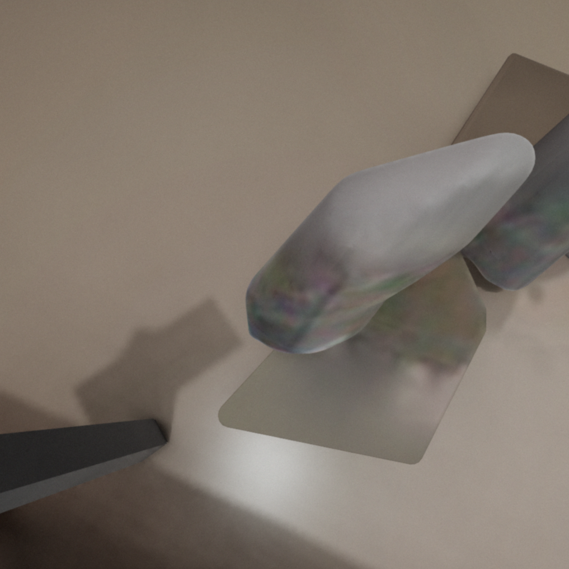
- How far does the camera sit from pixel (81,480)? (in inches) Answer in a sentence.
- Pixel (81,480) lies at roughly 14.4 in from the camera.
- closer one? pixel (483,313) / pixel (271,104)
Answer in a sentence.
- Between pixel (483,313) and pixel (271,104), the lens is nearest to pixel (483,313).
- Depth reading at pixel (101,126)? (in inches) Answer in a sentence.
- The distance between the lens and pixel (101,126) is 28.0 in.
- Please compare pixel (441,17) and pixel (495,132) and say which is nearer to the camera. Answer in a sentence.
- When pixel (441,17) and pixel (495,132) are compared by distance to the camera, the closer is pixel (495,132).
